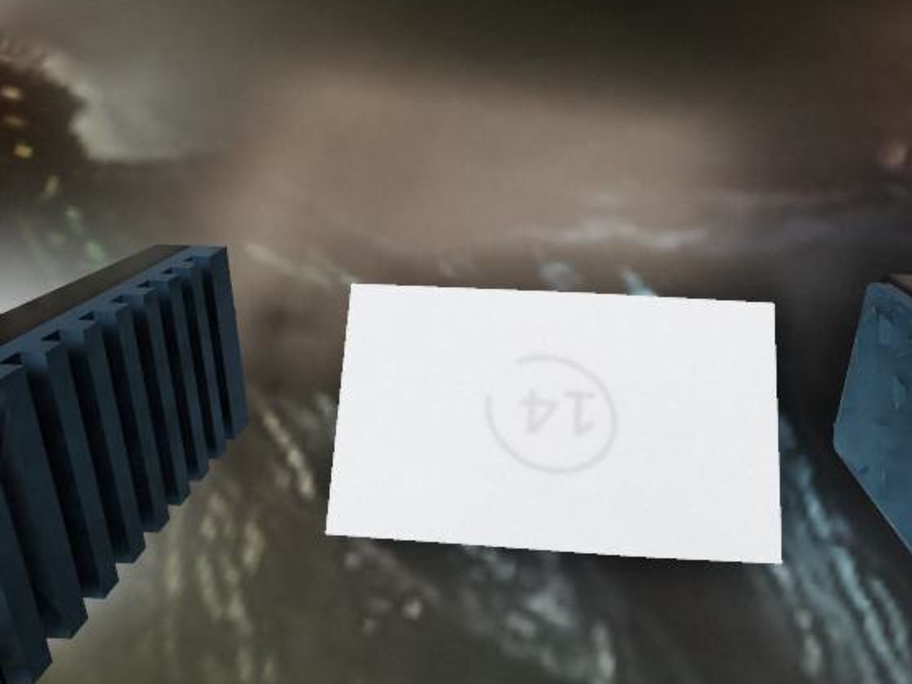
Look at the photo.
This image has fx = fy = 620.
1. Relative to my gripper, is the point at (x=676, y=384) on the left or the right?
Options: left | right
right
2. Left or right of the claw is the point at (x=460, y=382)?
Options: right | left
left
